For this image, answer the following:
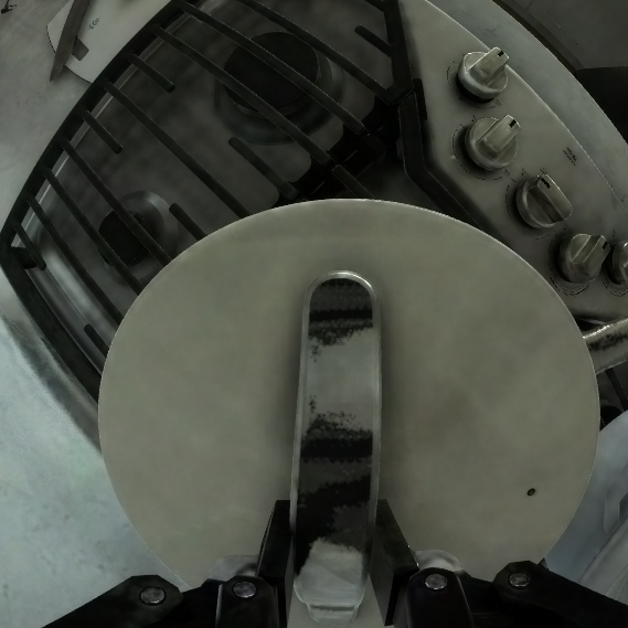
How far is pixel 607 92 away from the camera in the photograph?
39.2 cm

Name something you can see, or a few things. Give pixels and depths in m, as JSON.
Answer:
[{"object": "stove knob", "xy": [547, 203], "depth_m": 0.218}, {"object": "knife", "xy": [73, 16], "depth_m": 0.258}, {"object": "hob grate", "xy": [392, 16], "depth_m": 0.210}]

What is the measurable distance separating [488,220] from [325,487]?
0.25m

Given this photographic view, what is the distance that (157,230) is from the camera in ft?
1.02

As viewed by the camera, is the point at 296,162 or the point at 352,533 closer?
the point at 352,533

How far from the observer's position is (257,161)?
0.786 feet

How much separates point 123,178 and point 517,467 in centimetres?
40.2

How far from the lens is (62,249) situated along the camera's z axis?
26.6cm

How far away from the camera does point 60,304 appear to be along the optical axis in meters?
0.32

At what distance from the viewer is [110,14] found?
0.26m

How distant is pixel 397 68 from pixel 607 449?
0.35 meters

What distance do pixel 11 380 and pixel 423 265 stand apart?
382 millimetres

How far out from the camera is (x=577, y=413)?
9.5cm

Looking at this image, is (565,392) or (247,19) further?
(247,19)

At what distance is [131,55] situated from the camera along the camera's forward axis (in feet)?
0.76

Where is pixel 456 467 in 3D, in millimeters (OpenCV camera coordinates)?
(47, 51, 102)

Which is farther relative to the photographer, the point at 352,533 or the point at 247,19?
the point at 247,19

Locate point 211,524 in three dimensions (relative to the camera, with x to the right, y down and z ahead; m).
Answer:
(-0.040, 0.084, 0.118)
